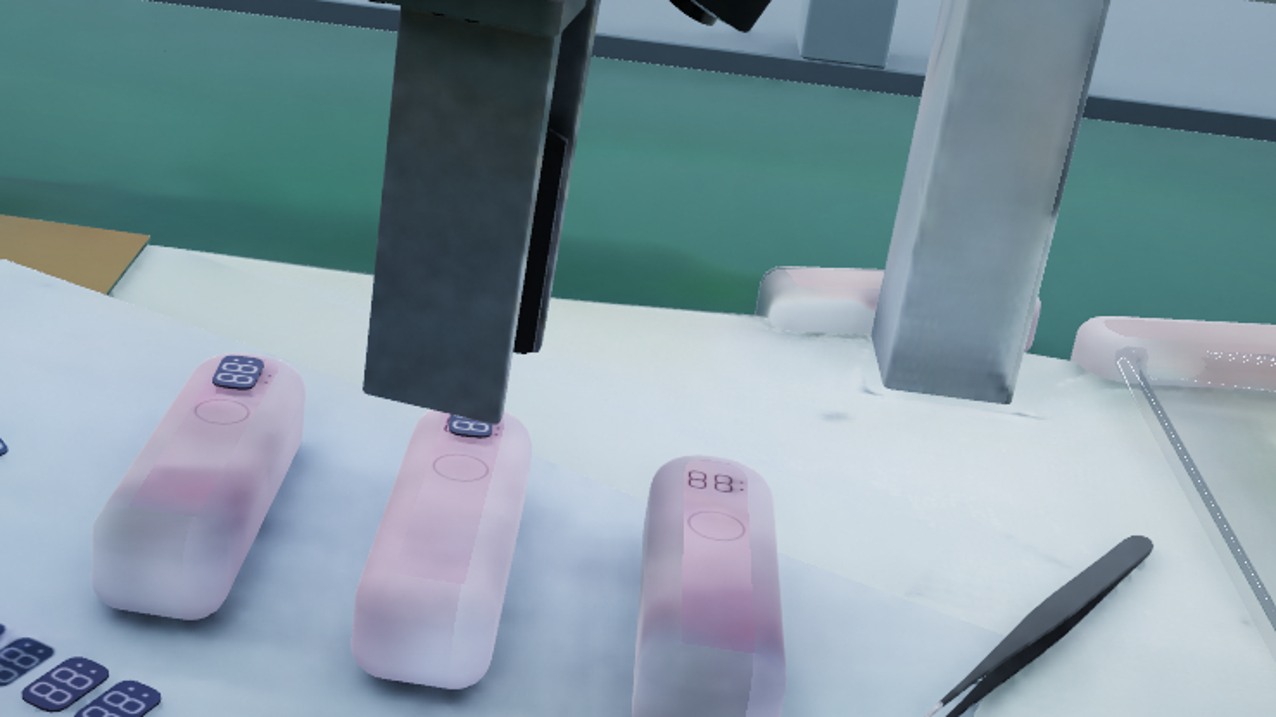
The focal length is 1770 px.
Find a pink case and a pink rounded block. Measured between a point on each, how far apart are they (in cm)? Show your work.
Pink case: at (686, 607), depth ≈ 36.7 cm
Pink rounded block: at (199, 534), depth ≈ 37.4 cm
Offset in the image plane ≈ 10.3 cm
Depth offset = 37.4 - 36.7 = 0.7 cm
Total distance = √(offset in the image plane² + depth offset²) = √(10.3² + 0.7²) = 10.3 cm
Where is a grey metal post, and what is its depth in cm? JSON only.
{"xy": [971, 114], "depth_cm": 51.1}
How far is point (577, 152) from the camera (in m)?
0.77
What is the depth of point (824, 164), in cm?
79.2
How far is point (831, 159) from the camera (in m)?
0.80
